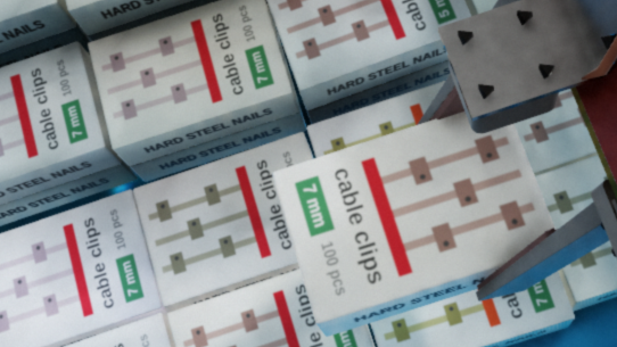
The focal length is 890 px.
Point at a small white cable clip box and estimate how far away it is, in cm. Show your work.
Position in the image: (439, 237)
Edges: (296, 255), (536, 178)
Span in the image = sqrt((536 - 296)^2 + (255 - 178)^2) = 252 px
Actual span ≈ 9.2 cm
Distance = focal length * actual span / span in the image = 890 * 9.2 / 252 = 32.5 cm
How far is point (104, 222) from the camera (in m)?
0.47
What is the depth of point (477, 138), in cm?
33.1
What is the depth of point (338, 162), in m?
0.34
